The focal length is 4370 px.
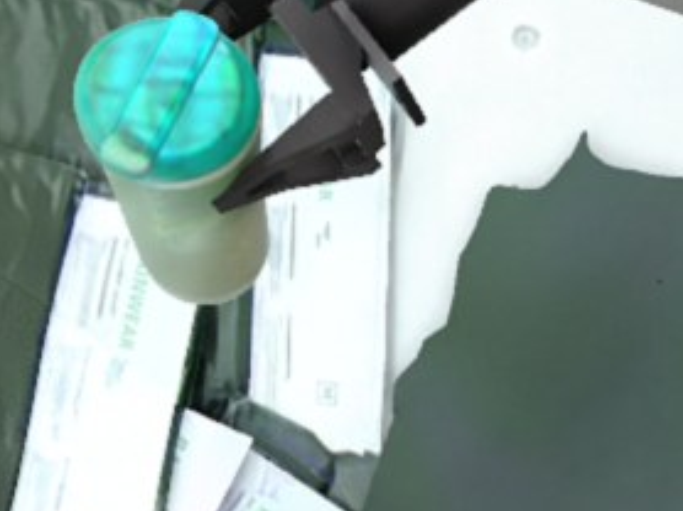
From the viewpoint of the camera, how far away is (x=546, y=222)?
2.26 meters

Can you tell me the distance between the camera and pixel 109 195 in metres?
2.23

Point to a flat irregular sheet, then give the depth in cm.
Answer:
[664, 369], 222.8 cm

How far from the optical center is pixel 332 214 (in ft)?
7.39

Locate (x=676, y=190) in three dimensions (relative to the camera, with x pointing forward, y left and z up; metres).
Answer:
(2.268, -0.174, 0.034)

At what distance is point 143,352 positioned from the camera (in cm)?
219.6

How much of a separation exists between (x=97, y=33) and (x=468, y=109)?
19.9cm

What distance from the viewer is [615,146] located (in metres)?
2.29

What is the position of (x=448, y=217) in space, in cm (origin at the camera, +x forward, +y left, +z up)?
(227.0, -5.5, 2.0)

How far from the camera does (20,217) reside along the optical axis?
87.64 inches

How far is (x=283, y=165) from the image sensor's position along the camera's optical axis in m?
1.96

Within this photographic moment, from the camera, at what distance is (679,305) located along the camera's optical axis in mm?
2242

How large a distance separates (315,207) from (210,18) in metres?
0.25
